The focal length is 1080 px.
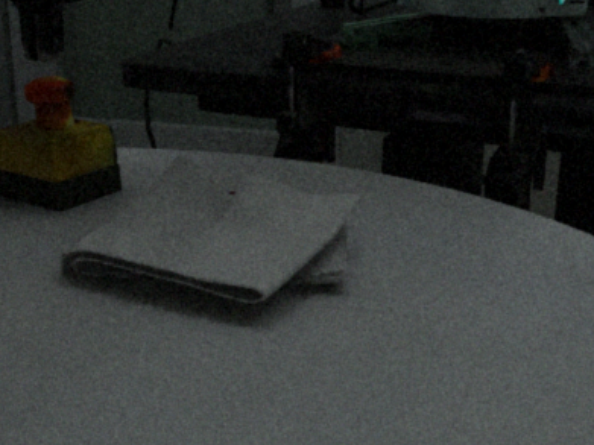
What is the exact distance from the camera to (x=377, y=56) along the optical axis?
1.050 metres

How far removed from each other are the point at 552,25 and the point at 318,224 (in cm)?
48.1

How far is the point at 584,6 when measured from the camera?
3.451 feet

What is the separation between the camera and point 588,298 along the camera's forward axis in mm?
668

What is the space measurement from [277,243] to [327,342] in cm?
9.1

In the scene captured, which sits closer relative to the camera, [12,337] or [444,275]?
[12,337]

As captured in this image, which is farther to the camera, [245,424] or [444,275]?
[444,275]

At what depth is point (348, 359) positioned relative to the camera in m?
0.585

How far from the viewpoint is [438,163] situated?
3.399 feet

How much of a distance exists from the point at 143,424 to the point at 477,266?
0.944ft

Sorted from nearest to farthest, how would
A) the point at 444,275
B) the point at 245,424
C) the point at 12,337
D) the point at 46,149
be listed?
the point at 245,424 < the point at 12,337 < the point at 444,275 < the point at 46,149

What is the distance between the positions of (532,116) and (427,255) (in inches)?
8.92

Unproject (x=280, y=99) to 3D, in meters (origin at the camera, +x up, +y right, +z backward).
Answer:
(0.114, -0.016, -1.015)

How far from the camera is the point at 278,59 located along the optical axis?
1048 mm

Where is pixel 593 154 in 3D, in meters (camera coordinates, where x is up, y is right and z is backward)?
(0.060, 0.263, -0.981)

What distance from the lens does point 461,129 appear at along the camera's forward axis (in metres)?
1.028

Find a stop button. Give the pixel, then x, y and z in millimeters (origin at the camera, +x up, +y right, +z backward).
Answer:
[66,179], at (32, -175, -821)

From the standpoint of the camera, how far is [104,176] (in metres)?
0.851

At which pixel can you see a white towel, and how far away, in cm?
(292, 239), 67.8 cm
